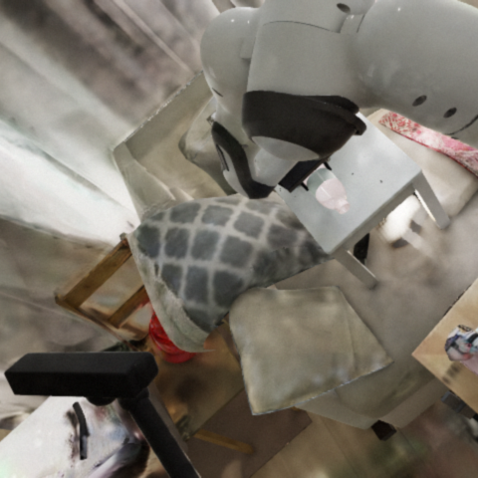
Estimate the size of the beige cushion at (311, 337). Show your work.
True size ≈ 31.1 cm
Edges: (239, 355), (364, 324)
Apparent size = √((364 - 239)² + (355 - 324)²) = 129 px
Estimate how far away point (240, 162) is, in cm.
78.6
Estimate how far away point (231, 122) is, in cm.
72.2
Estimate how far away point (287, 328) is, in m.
1.29
